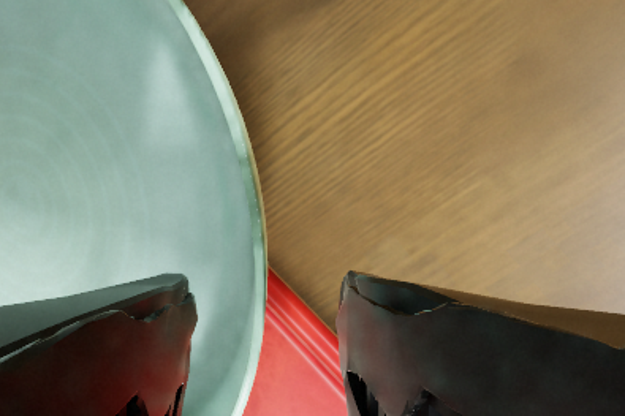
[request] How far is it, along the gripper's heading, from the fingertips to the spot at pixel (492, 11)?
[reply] Something like 4.2cm.
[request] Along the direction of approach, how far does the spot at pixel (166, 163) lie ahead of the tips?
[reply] 4.0cm along the approach axis.
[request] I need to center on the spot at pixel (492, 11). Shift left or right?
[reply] Hmm, right.
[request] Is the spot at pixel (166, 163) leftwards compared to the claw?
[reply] Yes
